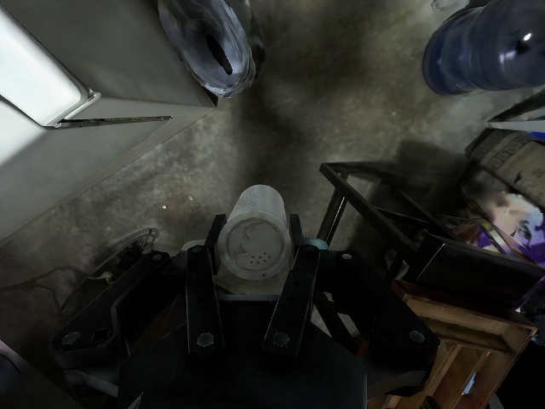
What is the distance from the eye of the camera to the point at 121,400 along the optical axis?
8.3cm

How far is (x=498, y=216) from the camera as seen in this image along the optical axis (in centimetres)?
109.2

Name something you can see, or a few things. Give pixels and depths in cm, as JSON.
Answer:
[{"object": "trash can", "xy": [189, 29], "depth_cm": 90.0}, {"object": "white shaker container", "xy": [248, 201], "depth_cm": 17.9}, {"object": "black metal-frame stand", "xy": [443, 257], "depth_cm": 50.6}]

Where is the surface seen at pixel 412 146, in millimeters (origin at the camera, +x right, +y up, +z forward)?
(580, 242, 1139)

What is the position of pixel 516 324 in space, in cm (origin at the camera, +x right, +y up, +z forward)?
(46.2, -22.7, 52.0)

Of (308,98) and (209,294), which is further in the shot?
(308,98)

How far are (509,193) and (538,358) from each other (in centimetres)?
58.7

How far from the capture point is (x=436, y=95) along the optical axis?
1.080 m

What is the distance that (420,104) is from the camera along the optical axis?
1.088m

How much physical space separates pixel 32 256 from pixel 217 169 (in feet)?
2.968

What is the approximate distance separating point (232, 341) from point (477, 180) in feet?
4.492

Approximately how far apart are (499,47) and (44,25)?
3.083ft

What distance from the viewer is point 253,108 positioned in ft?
3.472

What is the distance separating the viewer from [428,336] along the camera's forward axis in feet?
0.318

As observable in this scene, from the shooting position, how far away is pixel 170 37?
2.436 ft

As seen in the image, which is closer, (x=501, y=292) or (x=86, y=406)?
(x=501, y=292)

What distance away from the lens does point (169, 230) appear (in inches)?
47.05

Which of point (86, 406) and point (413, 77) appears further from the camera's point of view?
point (86, 406)
